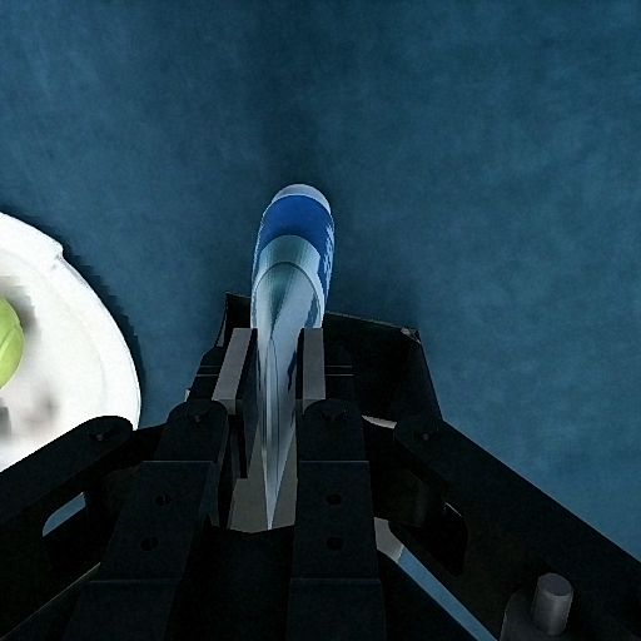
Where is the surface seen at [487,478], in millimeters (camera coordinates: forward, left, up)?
(108, -30, -28)

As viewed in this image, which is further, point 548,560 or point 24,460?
point 24,460

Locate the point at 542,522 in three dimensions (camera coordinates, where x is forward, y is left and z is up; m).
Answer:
(0.099, -0.036, -0.033)

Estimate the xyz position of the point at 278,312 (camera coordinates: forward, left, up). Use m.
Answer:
(0.145, 0.010, 0.002)

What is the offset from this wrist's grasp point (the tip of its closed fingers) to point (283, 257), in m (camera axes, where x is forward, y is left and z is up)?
(0.023, 0.000, 0.033)

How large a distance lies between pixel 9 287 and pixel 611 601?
337 mm

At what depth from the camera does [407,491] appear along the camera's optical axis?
120 millimetres

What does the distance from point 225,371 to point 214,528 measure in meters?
0.048

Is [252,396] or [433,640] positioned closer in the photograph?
[433,640]

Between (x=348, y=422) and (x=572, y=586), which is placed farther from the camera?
(x=348, y=422)

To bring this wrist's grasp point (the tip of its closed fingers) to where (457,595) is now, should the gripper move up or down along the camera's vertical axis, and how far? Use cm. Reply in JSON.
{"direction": "down", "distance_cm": 3.7}

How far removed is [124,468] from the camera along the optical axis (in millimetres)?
118

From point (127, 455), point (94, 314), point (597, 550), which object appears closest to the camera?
point (597, 550)

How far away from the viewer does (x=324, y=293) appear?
209 mm

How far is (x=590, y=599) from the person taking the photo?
86 mm

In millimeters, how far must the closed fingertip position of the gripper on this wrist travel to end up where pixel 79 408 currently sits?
256

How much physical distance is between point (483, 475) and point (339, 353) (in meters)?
0.058

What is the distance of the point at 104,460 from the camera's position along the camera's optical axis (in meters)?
0.114

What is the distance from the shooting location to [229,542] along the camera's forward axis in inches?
3.81

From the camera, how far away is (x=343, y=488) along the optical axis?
0.099 metres

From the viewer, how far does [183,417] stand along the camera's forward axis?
4.92 inches

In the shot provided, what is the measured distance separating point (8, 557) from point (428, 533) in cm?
7.6

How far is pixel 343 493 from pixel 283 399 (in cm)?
4.8

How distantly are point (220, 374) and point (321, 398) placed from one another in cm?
2.5

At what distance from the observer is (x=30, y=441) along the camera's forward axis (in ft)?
1.273

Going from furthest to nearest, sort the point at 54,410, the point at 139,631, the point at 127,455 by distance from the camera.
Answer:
the point at 54,410 > the point at 127,455 > the point at 139,631

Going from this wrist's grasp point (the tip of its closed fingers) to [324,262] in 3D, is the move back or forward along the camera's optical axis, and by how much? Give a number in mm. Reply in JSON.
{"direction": "forward", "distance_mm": 55}
